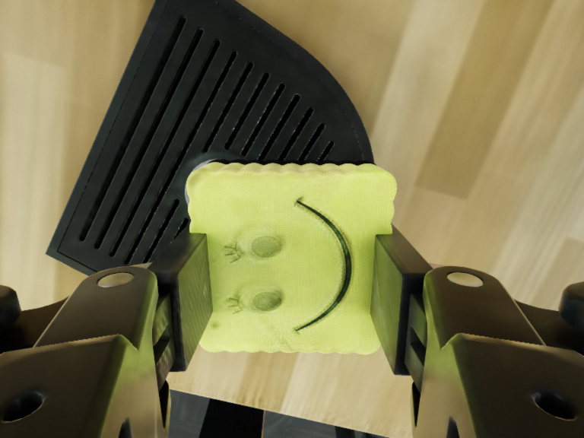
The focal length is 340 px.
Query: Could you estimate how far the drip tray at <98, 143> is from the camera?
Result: 12.6 cm.
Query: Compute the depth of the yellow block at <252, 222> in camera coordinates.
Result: 8.3 cm.
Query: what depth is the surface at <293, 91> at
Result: 11.9 cm.
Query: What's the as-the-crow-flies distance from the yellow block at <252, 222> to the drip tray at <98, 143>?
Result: 8.0 cm.
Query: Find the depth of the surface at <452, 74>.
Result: 14.6 cm.
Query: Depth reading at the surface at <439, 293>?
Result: 4.9 cm.
